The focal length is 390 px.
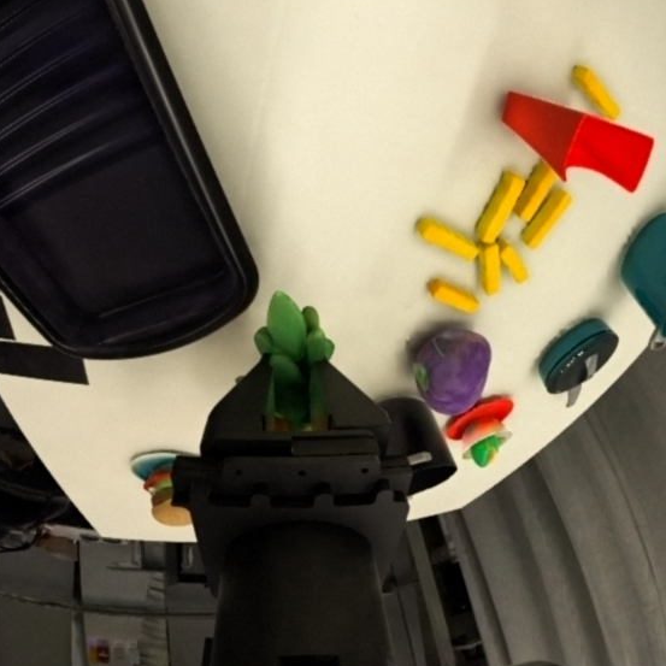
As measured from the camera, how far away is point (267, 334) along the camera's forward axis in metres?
0.176

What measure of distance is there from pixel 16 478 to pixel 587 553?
6.502 feet

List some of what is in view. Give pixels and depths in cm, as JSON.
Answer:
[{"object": "red plate", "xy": [464, 422], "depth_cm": 49.3}, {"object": "yellow fry", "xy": [490, 288], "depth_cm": 28.9}, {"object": "black baking tray", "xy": [62, 200], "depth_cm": 16.8}, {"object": "red box", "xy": [548, 128], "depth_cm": 15.7}]

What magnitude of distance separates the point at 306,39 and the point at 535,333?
35.8cm

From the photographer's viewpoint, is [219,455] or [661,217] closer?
[219,455]

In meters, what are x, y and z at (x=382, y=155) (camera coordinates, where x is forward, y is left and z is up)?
(0.202, -0.030, 0.098)

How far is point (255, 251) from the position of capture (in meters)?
0.231

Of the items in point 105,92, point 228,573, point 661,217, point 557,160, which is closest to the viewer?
point 228,573

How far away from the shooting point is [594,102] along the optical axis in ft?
0.630

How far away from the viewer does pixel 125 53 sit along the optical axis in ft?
0.411

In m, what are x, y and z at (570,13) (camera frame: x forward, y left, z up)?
(0.148, -0.154, 0.184)

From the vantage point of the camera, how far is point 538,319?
36.6 cm

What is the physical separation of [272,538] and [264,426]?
4.3 centimetres

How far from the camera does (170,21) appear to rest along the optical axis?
123mm

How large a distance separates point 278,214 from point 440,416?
34.8 centimetres

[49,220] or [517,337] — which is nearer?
[49,220]

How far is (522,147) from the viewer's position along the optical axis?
0.215m

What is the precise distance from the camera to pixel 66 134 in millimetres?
142
